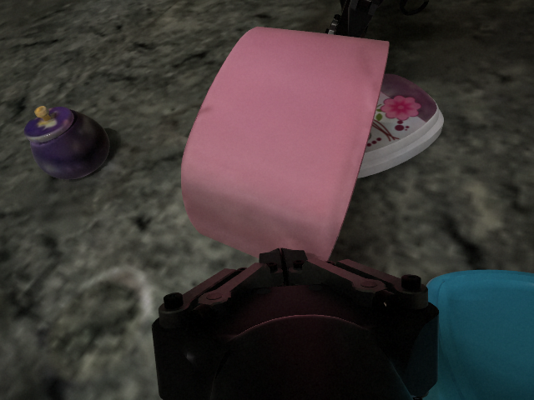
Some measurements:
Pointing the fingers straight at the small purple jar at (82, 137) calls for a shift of nine inches left and three inches up.
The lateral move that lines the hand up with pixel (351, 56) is two inches right.
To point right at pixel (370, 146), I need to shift four inches right and three inches up.
